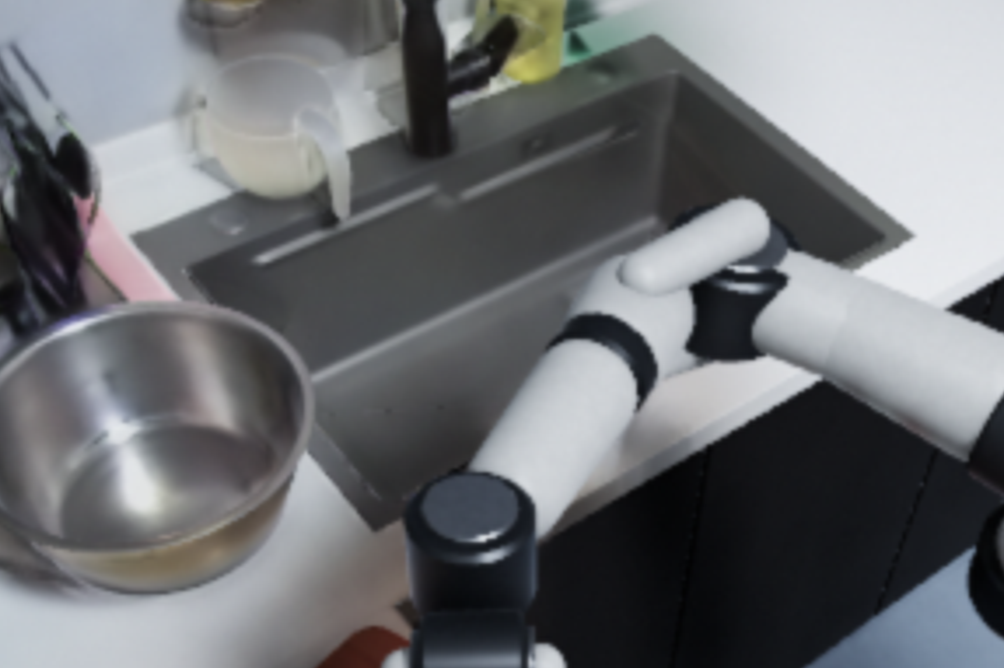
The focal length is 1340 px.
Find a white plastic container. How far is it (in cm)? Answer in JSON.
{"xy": [271, 127], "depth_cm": 126.0}
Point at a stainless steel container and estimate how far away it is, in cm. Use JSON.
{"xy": [120, 424], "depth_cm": 113.4}
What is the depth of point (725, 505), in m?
1.36
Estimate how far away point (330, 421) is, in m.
1.44
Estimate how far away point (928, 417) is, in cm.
79.8
